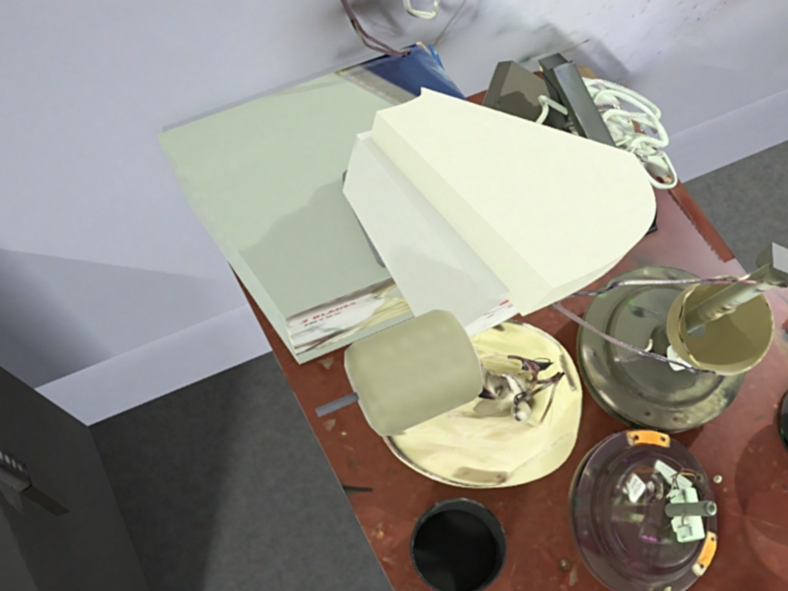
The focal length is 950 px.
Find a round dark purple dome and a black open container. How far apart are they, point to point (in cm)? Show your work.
Round dark purple dome: at (665, 517), depth ≈ 110.1 cm
Black open container: at (441, 541), depth ≈ 115.6 cm
Difference across the image ≈ 26.2 cm
Depth difference = 115.6 - 110.1 = 5.5 cm
Total distance = sqrt(difference across the image^2 + depth difference^2) = sqrt(26.2^2 + 5.5^2) = 26.8 cm
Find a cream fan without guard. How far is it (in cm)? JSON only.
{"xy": [437, 418], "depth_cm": 112.5}
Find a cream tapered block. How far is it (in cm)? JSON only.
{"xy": [574, 206], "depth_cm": 89.9}
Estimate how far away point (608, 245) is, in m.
0.889
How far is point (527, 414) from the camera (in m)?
1.085
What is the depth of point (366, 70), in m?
1.114
